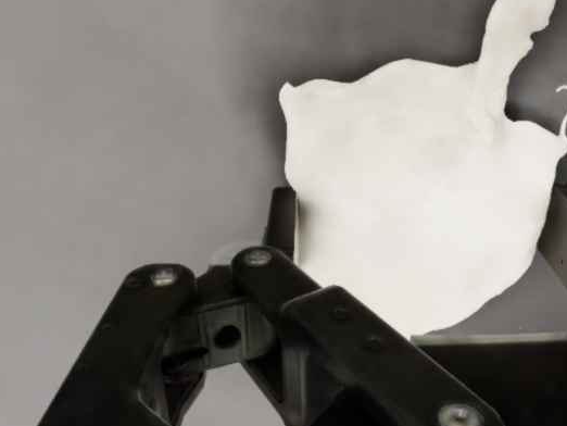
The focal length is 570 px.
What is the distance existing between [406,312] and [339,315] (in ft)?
0.256

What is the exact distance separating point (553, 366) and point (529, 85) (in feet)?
0.287

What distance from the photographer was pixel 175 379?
0.120 m

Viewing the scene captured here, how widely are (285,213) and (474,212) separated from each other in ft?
0.175

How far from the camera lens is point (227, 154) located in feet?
0.535

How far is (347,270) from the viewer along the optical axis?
160mm

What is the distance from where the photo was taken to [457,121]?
14.4cm

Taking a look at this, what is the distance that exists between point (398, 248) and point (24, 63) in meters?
0.111

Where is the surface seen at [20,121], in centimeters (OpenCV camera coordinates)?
(-7.1, -2.5, 16.1)

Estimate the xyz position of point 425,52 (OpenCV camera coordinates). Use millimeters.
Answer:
(38, -42, 146)

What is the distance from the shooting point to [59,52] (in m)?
0.151

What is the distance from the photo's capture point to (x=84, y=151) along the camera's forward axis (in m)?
0.164

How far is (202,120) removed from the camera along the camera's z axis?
0.519ft

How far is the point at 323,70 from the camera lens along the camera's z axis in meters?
0.150

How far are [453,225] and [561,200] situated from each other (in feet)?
0.096

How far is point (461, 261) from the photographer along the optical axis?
16.0 cm

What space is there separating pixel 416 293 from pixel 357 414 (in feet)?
0.284

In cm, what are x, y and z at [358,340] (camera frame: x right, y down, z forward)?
(1.2, 2.0, 8.8)
